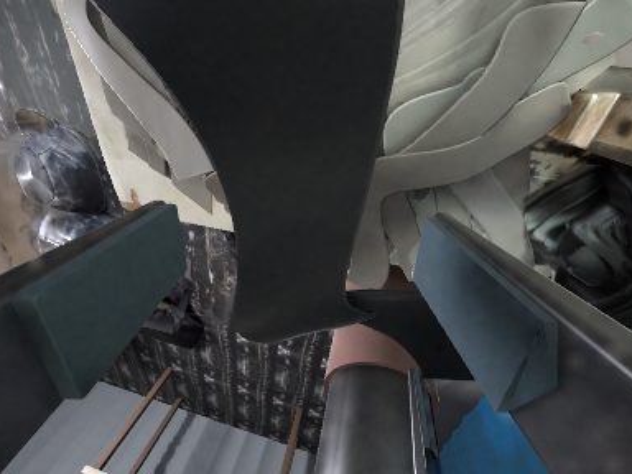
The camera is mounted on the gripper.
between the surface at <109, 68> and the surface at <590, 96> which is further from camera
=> The surface at <109, 68> is deeper.
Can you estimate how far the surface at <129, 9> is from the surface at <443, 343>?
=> approx 177 mm
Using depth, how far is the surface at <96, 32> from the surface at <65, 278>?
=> Looks like 316 mm.
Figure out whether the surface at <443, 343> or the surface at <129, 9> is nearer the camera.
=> That would be the surface at <129, 9>.
